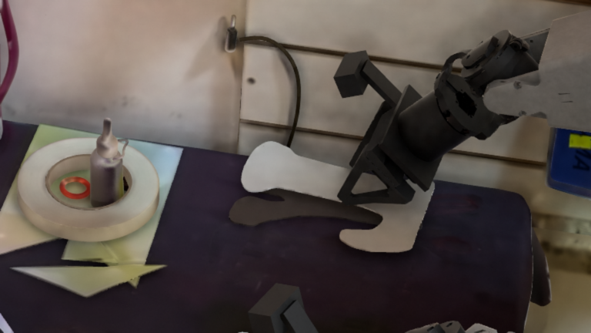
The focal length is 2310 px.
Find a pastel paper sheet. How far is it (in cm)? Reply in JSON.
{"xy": [134, 247], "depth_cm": 223.0}
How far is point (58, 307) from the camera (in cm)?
216.3
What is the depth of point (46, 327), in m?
2.142
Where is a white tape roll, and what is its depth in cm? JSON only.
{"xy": [61, 219], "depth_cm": 222.5}
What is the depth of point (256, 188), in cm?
228.6
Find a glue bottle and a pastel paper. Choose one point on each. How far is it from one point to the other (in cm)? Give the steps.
Glue bottle: pixel (103, 176), depth ≈ 223.2 cm
Pastel paper: pixel (84, 251), depth ≈ 221.7 cm
Difference in the image plane ≈ 7.4 cm
Depth difference = 223.2 − 221.7 = 1.5 cm
Straight-line distance = √(difference in the image plane² + depth difference²) = √(7.4² + 1.5²) = 7.6 cm
